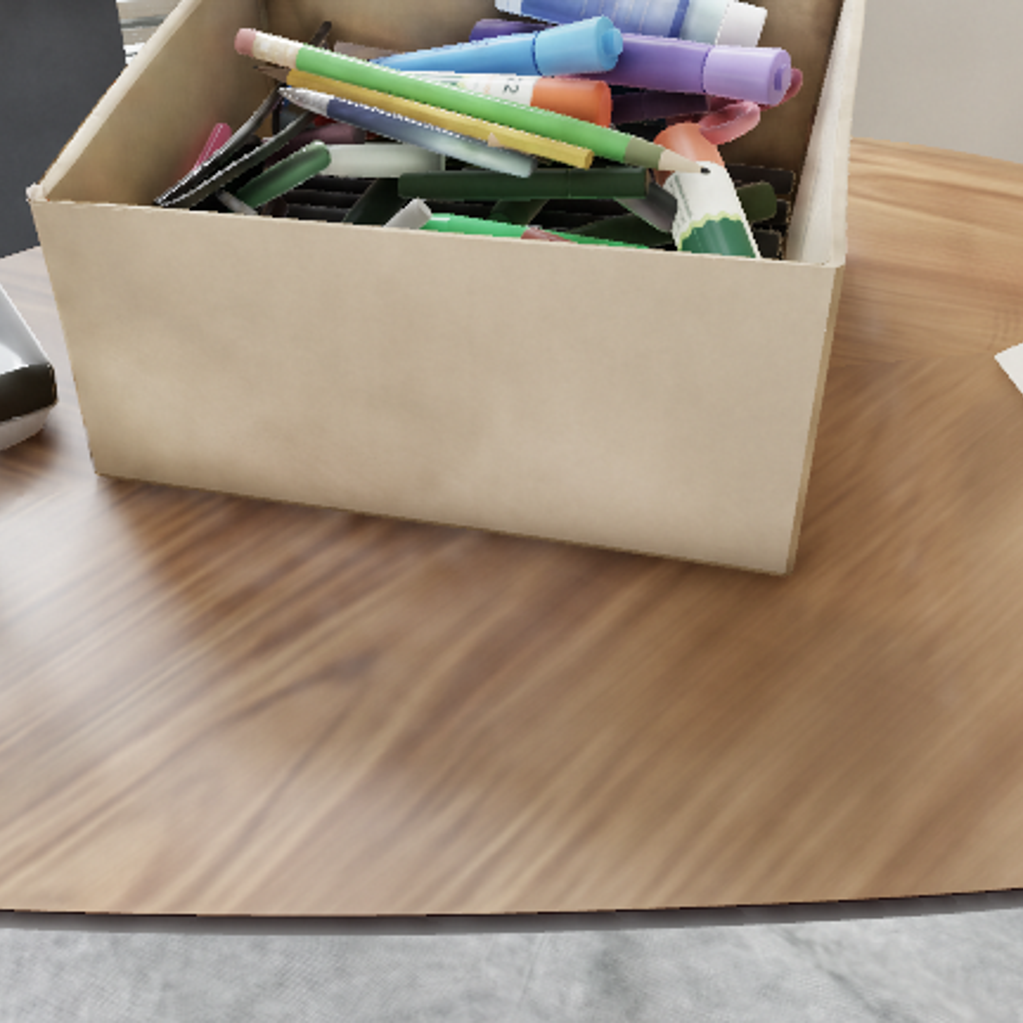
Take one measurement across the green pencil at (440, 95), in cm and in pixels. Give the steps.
True size ≈ 17.8 cm
Opposite edges: (237, 37), (710, 172)
Apparent size = sqrt((710 - 237)^2 + (172 - 37)^2) = 492 px
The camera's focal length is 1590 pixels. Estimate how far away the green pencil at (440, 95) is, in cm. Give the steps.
Distance = focal length * true size / apparent size = 1590 * 17.8 / 492 = 57.5 cm
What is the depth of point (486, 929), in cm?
40.0
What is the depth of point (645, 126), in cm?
58.9
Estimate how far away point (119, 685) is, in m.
0.462
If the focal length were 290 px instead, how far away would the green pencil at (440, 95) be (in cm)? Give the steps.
Distance = focal length * true size / apparent size = 290 * 17.8 / 492 = 10.5 cm
